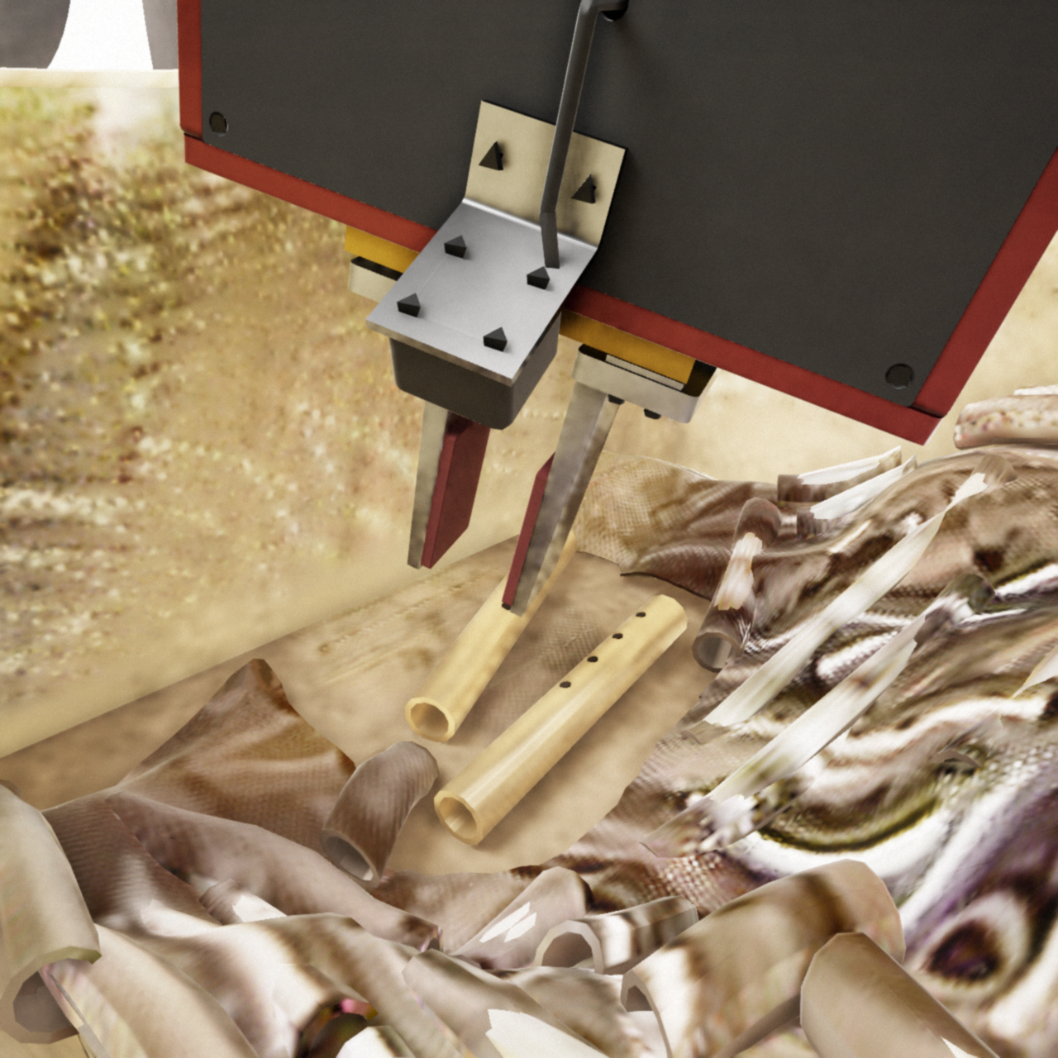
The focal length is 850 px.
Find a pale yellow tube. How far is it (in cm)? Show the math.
Pixel: (625, 655)
Edge pixels: (542, 696), (582, 735)
Apparent size = sqrt((582 - 542)**2 + (735 - 696)**2) = 56 px
Actual size ~ 1.5 cm
Distance = focal length * actual size / apparent size = 850 * 1.5 / 56 = 22.8 cm
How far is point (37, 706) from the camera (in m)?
0.220
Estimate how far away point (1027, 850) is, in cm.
13.6
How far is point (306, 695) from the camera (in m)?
0.243
